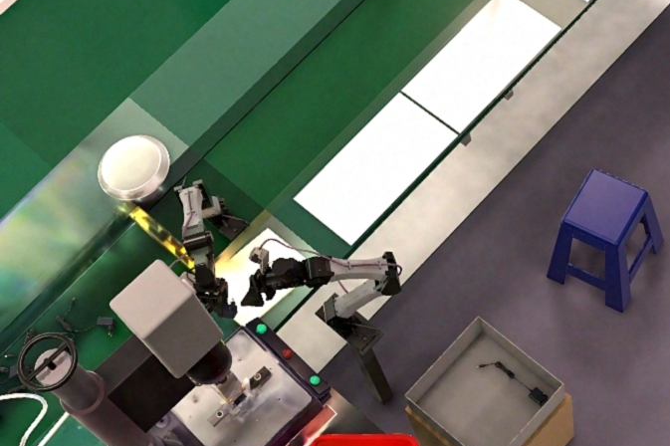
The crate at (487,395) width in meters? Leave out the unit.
0.40
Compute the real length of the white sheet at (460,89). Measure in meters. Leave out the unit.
0.54
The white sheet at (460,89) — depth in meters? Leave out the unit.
4.58
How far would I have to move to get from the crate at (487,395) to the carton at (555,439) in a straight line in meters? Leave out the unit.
0.34
